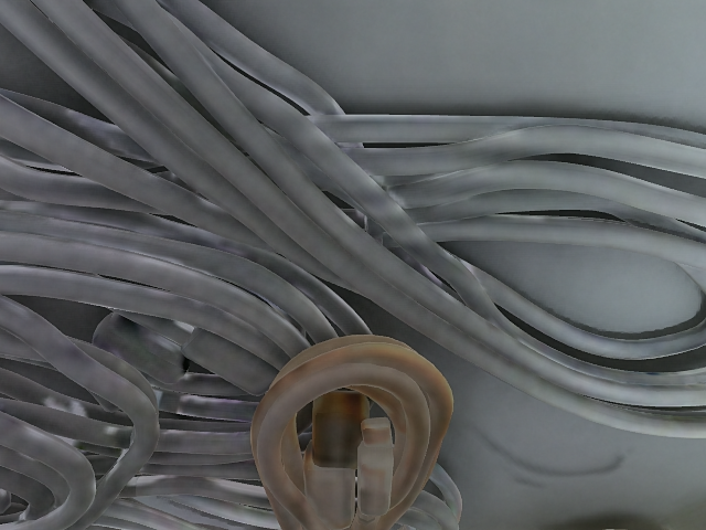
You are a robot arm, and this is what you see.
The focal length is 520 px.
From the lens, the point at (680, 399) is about 9.1 centimeters away.
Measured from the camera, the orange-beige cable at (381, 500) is 7.7 centimeters away.
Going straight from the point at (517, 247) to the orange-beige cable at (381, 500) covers 4.5 centimeters.
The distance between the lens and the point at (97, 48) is 5.0 centimeters.
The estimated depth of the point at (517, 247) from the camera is 8.7 centimeters.
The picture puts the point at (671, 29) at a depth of 6.8 centimeters.
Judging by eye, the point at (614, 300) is 9.6 centimeters from the camera.
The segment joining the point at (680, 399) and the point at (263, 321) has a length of 7.3 centimeters.
